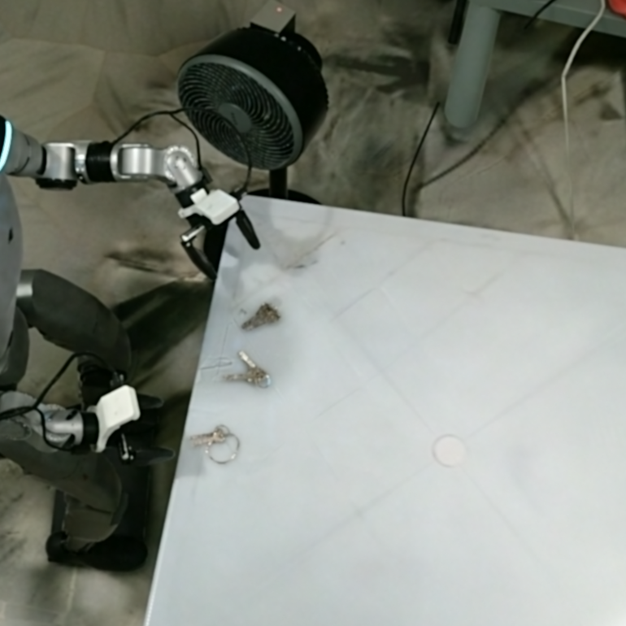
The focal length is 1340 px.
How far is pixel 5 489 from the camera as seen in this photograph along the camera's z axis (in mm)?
2724

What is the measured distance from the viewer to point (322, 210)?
2.180m

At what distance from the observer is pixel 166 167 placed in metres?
2.001

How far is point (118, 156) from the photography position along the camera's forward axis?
2011mm

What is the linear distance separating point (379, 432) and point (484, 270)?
329 mm

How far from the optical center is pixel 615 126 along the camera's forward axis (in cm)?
319.6

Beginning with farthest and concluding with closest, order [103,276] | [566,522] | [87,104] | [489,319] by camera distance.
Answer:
[87,104], [103,276], [489,319], [566,522]

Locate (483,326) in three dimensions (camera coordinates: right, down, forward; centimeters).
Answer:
(26.5, 2.1, 209.3)

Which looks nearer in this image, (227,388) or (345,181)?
(227,388)

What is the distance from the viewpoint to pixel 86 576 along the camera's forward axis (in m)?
2.649

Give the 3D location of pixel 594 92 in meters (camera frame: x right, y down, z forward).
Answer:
(0.676, -0.530, 3.239)

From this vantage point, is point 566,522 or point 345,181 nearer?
point 566,522

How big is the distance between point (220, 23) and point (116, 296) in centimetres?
79.1

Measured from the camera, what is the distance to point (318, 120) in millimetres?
2309

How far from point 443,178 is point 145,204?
27.17 inches

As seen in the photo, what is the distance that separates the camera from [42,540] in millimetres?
2679

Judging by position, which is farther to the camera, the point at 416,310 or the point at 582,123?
the point at 582,123

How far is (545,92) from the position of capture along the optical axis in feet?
10.611

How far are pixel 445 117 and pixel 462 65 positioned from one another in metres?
0.209

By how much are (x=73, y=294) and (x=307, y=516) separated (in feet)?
1.904

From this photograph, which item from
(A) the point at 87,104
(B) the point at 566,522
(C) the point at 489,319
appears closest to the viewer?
(B) the point at 566,522

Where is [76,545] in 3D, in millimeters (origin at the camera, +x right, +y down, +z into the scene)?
(-456, 449, 2566)

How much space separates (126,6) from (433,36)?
2.497 feet
